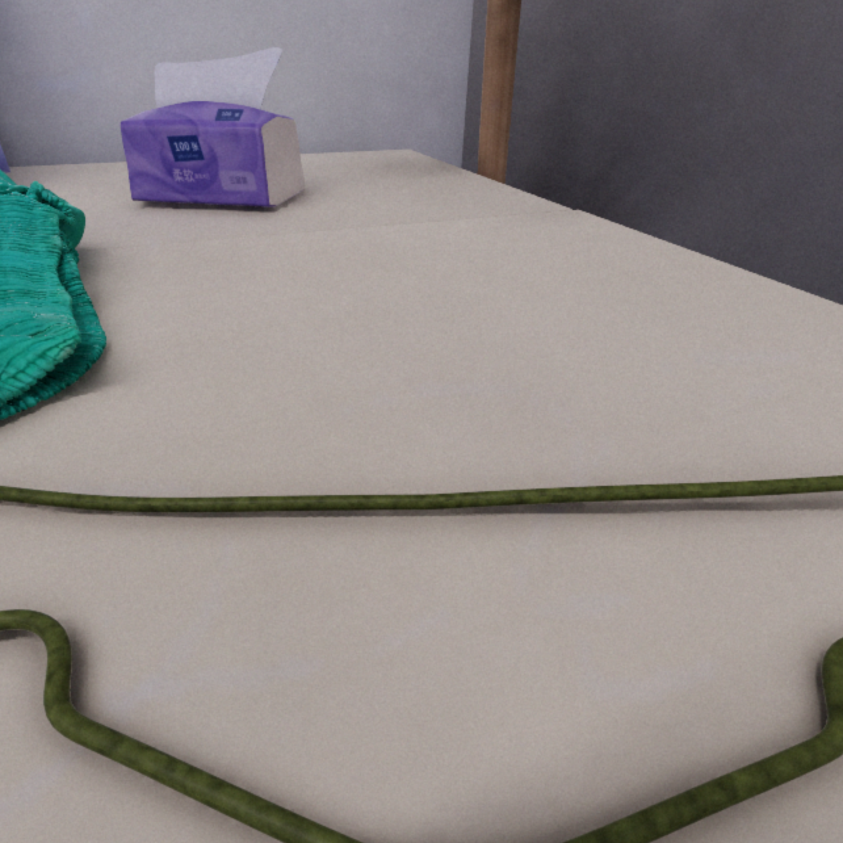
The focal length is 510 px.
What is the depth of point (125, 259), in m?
0.316
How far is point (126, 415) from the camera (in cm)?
17.7
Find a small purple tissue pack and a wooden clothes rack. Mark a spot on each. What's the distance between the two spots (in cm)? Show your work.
Small purple tissue pack: at (180, 163), depth ≈ 40.4 cm
Wooden clothes rack: at (503, 45), depth ≈ 50.9 cm
Gap in the image plane ≈ 33.3 cm
Depth gap = 50.9 - 40.4 = 10.5 cm
Distance = √(gap in the image plane² + depth gap²) = √(33.3² + 10.5²) = 34.9 cm
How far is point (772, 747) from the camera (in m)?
0.091
